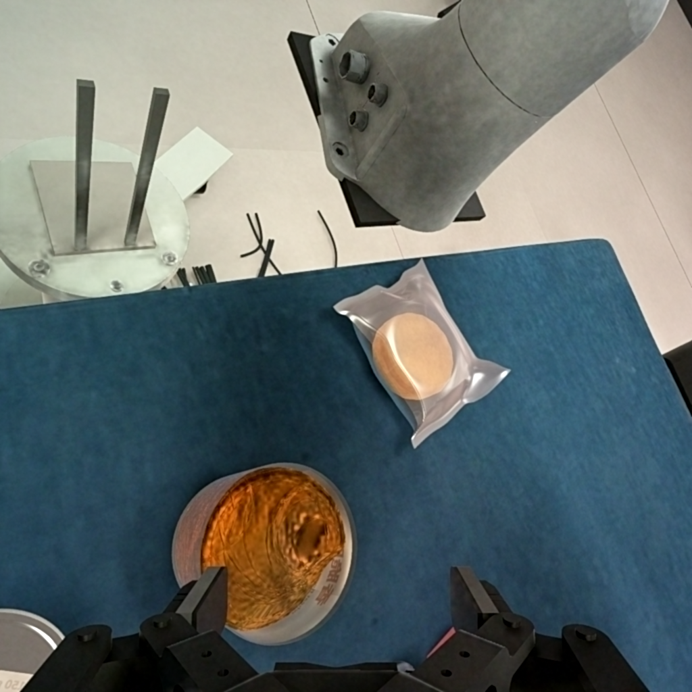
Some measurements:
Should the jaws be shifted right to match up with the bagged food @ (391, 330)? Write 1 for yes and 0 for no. 1
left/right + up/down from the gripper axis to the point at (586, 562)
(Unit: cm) Right 22.2 cm / down 9.1 cm
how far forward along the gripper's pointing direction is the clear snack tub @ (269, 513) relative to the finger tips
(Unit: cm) Roughly 4.7 cm
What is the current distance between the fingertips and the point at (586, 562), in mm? Roughly 342 mm
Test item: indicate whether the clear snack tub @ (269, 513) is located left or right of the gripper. Left
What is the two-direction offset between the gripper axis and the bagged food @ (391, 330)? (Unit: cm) Right 3.8 cm / up 11.5 cm
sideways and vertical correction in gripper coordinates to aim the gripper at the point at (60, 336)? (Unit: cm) Left 16.4 cm / up 10.4 cm
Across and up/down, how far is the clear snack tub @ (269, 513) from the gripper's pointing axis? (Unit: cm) Left 3.6 cm / up 1.3 cm
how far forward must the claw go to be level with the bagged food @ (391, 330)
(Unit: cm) Roughly 16.7 cm
